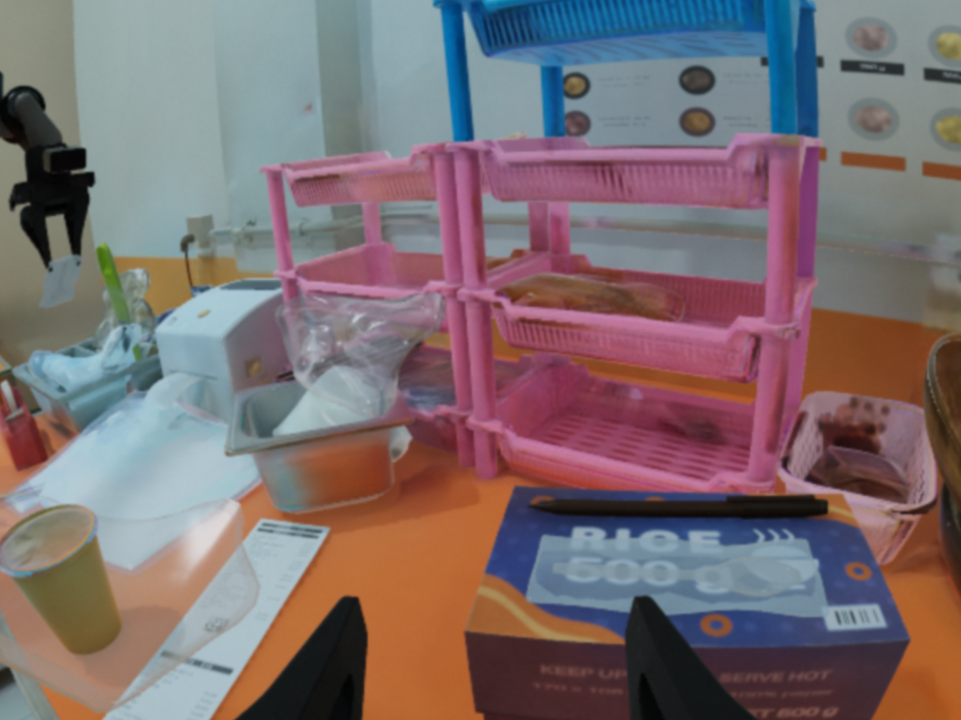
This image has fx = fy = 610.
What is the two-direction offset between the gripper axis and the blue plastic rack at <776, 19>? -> Adjust 188 mm to the right and 132 mm up.
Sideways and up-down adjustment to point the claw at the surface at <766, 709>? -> The offset is 108 mm to the right and 120 mm down.
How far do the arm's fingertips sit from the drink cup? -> It measures 393 mm.
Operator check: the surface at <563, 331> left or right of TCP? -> Right for the surface at <563, 331>.
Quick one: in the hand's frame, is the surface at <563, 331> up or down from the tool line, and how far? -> For the arm to point straight at the surface at <563, 331>, its up/down shift in the tool frame is 143 mm down.
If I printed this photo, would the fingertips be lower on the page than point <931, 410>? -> Yes.
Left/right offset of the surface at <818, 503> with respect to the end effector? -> 152 mm to the right to line up with the surface at <818, 503>.
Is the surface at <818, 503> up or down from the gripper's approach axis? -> In the gripper's own frame, the vertical direction toward the surface at <818, 503> is down.
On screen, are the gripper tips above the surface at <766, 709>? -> Yes.
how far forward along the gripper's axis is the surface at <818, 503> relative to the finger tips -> Roughly 116 mm ahead of the tips.
